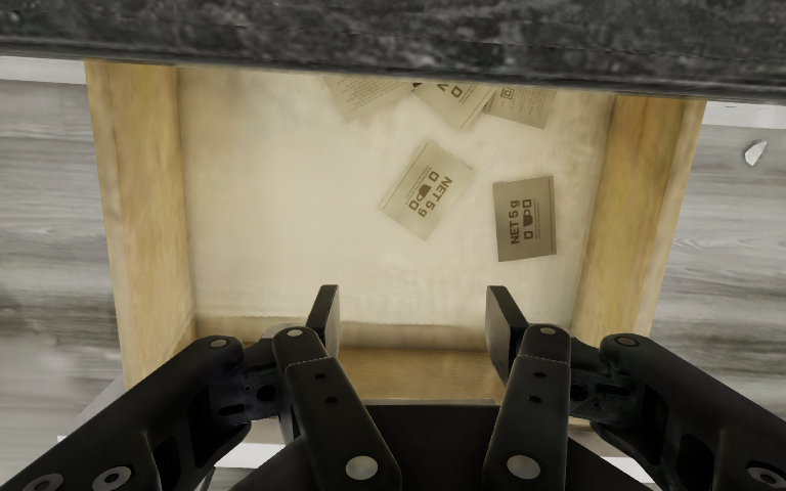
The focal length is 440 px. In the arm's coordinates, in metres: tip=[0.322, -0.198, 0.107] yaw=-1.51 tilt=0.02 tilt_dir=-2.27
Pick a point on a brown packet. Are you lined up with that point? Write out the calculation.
Brown packet: at (536, 233)
Spot straight below the gripper: (399, 213)
Offset right in the image ≈ 0.105 m
Offset up in the image ≈ -0.016 m
Image right, in the arm's axes = (cos(yaw), sin(yaw)) = (cos(-1.51), sin(-1.51)) = (0.061, -0.998)
Image up, in the arm's axes = (-sin(yaw), cos(yaw)) = (0.998, 0.061)
Move = offset right × image right + offset up × image up = 0.105 × (0.061, -0.998) + (-0.016) × (0.998, 0.061) = (-0.010, -0.106) m
New position = tip + move = (0.322, -0.198) + (-0.010, -0.106) = (0.312, -0.304) m
Distance to move = √((-0.010)² + (-0.106)²) = 0.106 m
Lined up (within 0.02 m)? 0.106 ≥ 0.02, so no
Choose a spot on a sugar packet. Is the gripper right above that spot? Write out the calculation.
Sugar packet: at (431, 181)
Spot straight below the gripper: (399, 213)
Offset right in the image ≈ 0.023 m
Offset up in the image ≈ 0.024 m
Image right, in the arm's axes = (cos(yaw), sin(yaw)) = (cos(-1.51), sin(-1.51)) = (0.061, -0.998)
Image up, in the arm's axes = (-sin(yaw), cos(yaw)) = (0.998, 0.061)
Move = offset right × image right + offset up × image up = 0.023 × (0.061, -0.998) + 0.024 × (0.998, 0.061) = (0.025, -0.021) m
New position = tip + move = (0.322, -0.198) + (0.025, -0.021) = (0.347, -0.219) m
Distance to move = √(0.025² + (-0.021)²) = 0.033 m
Lined up (within 0.02 m)? 0.033 ≥ 0.02, so no
